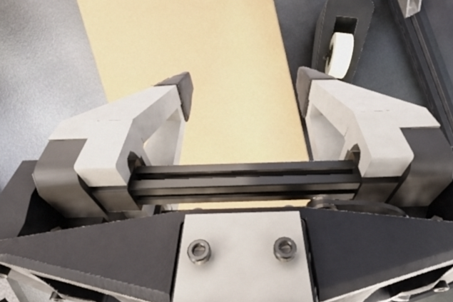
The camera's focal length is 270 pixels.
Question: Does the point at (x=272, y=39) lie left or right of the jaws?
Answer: Right

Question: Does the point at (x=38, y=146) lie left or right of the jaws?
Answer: Left

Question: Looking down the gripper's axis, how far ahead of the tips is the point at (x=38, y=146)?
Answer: 15.7 centimetres

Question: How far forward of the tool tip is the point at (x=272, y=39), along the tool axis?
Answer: 11.4 centimetres

